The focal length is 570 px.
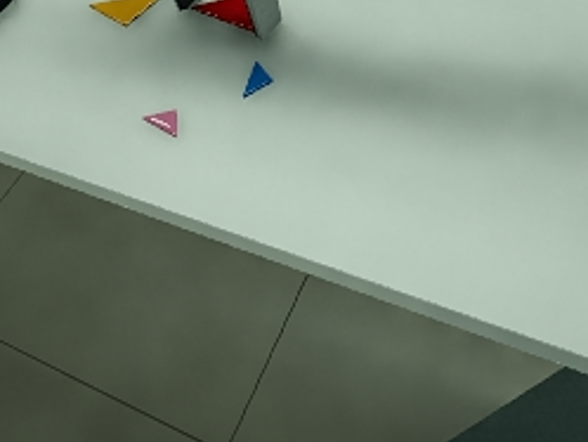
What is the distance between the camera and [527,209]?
1.198 ft

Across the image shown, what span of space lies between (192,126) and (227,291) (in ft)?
2.58

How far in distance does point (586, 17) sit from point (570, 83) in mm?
72

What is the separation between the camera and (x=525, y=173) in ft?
1.24

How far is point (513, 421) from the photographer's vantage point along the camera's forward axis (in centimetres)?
66.1

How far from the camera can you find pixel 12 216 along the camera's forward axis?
55.57 inches

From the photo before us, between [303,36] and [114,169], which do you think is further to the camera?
[303,36]

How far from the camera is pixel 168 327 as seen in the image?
3.920ft

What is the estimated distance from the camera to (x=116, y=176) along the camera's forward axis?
0.44 m

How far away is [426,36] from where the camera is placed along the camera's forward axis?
0.45 meters

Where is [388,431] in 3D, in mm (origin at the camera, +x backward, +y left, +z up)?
(-1023, -164, -353)

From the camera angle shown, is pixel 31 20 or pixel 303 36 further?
pixel 31 20

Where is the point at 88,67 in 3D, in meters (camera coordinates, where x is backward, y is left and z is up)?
(-0.511, 0.183, 0.139)

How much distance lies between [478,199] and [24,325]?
1.14 m

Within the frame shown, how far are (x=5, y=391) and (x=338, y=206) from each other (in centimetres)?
105.6

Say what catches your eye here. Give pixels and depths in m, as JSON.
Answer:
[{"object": "yellow tangram large triangle", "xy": [135, 3], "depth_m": 0.538}]

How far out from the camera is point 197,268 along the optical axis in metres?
1.25

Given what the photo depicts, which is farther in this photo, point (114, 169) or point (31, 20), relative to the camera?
point (31, 20)
